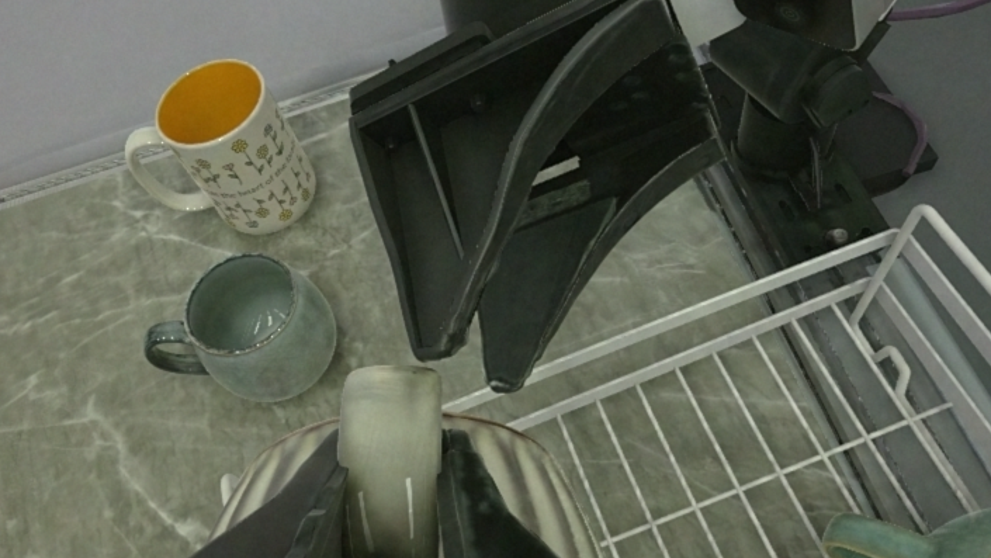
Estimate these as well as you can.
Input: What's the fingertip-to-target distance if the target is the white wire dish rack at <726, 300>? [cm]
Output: Estimated at 33.3 cm.
